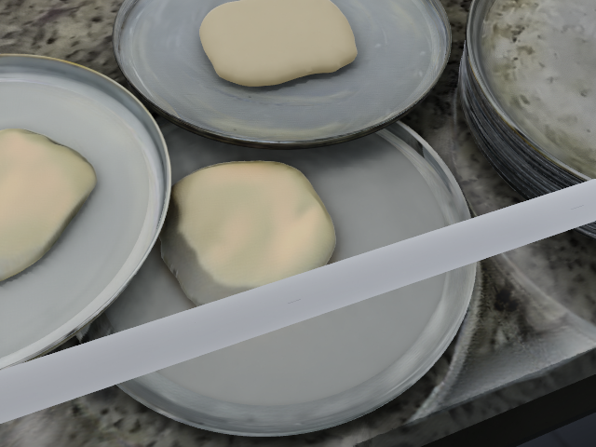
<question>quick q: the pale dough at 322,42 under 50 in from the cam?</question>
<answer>yes</answer>
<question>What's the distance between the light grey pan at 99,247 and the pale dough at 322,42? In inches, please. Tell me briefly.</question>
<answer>Roughly 12 in.</answer>
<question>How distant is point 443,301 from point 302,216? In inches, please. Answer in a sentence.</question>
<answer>The distance is about 5 in.</answer>
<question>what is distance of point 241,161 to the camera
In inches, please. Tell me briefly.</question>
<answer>Roughly 24 in from the viewpoint.</answer>
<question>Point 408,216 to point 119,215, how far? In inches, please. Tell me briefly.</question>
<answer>~10 in</answer>
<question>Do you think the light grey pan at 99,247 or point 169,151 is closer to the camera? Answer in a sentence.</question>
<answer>The light grey pan at 99,247 is nearer.</answer>
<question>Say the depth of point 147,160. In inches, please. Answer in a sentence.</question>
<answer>Its depth is about 24 in.</answer>
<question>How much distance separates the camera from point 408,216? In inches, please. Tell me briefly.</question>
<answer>23 in, roughly.</answer>
